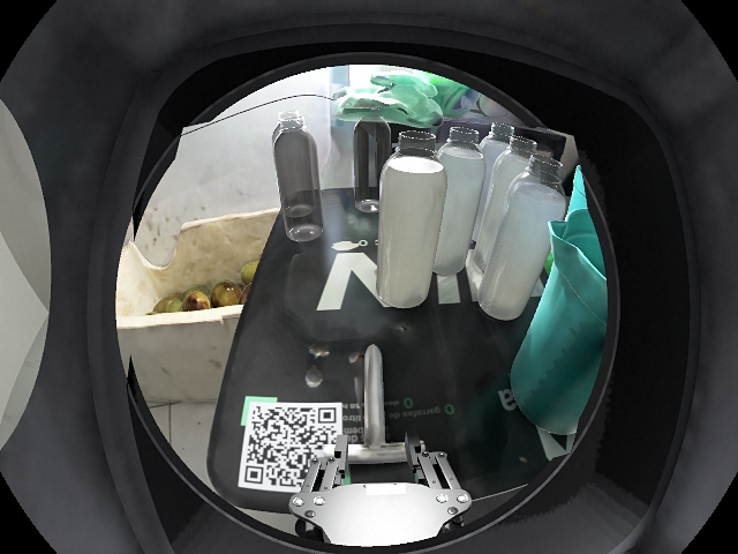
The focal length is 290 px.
When you look at this picture and think about how far things are from the camera, which would you say is nearer, the green plastic bag near (385, 95) or the point at (251, 236)?
The green plastic bag near (385, 95).
Camera distance of the filled clear bottle near (403, 226)? Give it in inches.
Approximately 10.9 inches.
Guess how far the point at (586, 66) is from the lens. Give it in inches.
Approximately 0.5 inches.
What is the true 3D distance from the green plastic bag near (385, 95) to the point at (173, 386)? Give it in inches.
Approximately 39.9 inches.
